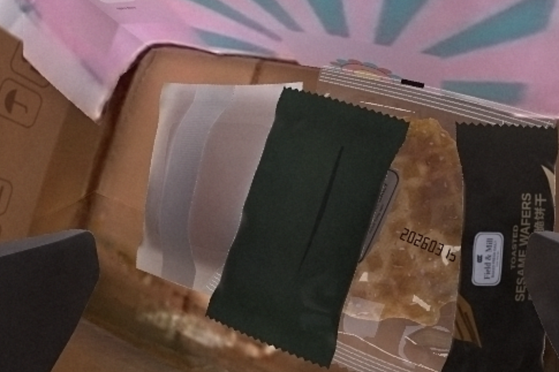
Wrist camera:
Prompt: What is the true length of the green cracker packet near (295, 266), not its size in pixels, in centimeters? Answer in a sentence.
Response: Measured along its longest side, the green cracker packet near (295, 266) is about 9.5cm.

Prompt: Give me the range from the camera to the black cracker packet near (493, 167). I need it in centimeters. Answer in a sentence.
Response: The distance from the camera to the black cracker packet near (493, 167) is 15.1cm.

